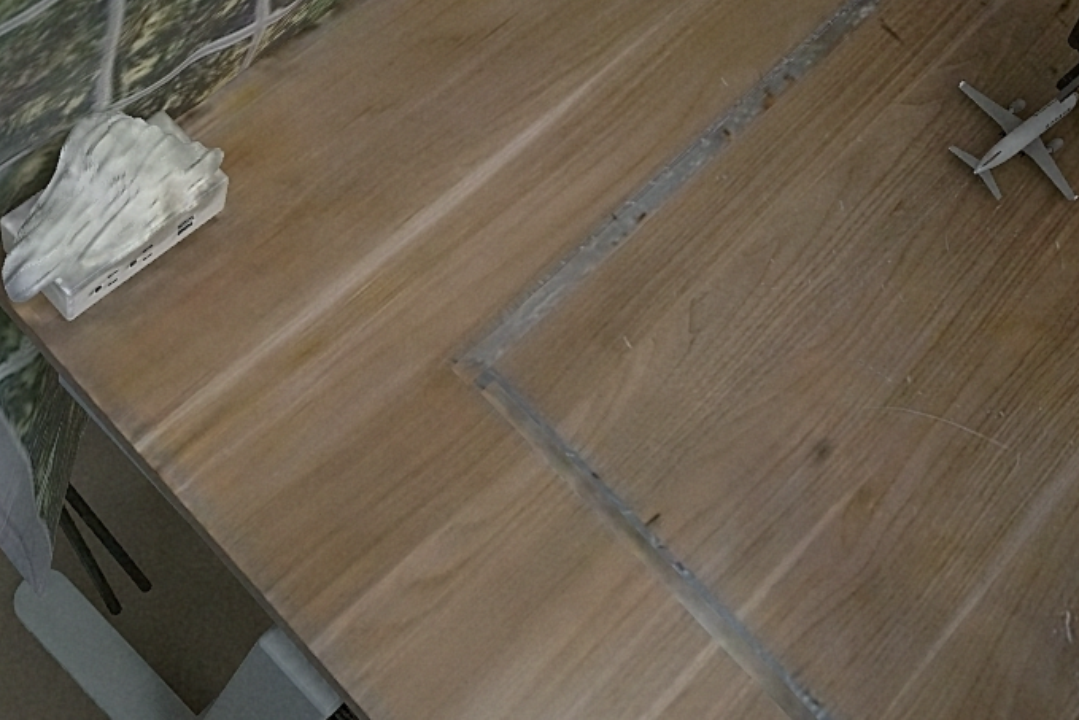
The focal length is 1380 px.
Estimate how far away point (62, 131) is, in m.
0.907
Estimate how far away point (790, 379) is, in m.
1.003
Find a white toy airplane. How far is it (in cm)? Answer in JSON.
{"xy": [1008, 147], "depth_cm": 109.9}
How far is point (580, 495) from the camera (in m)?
0.936
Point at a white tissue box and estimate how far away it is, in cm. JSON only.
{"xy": [197, 212], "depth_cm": 94.0}
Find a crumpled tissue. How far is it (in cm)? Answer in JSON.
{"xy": [85, 205], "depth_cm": 89.7}
